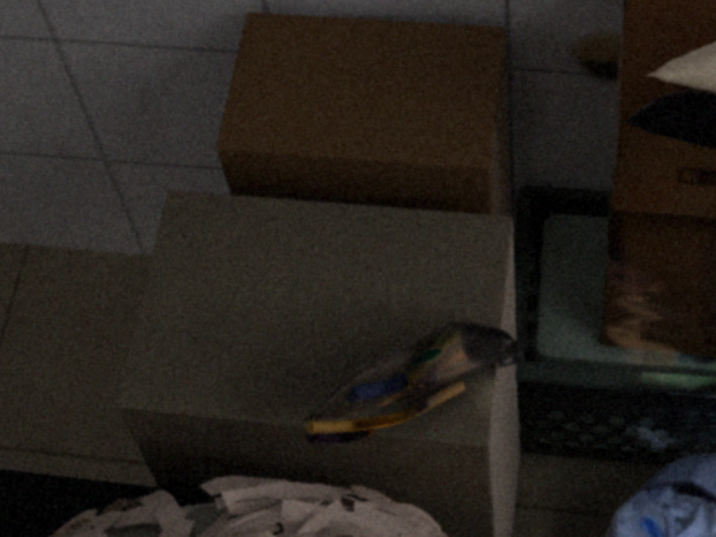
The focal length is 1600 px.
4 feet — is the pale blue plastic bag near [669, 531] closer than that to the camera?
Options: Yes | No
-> No
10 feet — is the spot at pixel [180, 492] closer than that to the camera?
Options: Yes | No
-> Yes
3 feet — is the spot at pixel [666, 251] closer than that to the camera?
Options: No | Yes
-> No
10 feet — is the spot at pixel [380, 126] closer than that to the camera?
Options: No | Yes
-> Yes
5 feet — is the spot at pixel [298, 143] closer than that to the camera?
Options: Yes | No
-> No
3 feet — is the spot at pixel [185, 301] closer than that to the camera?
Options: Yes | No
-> No
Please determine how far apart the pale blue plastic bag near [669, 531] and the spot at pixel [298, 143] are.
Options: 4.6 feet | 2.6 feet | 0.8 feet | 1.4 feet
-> 2.6 feet
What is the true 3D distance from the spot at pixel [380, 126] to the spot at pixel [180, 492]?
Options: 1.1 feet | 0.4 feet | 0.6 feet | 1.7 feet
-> 1.7 feet
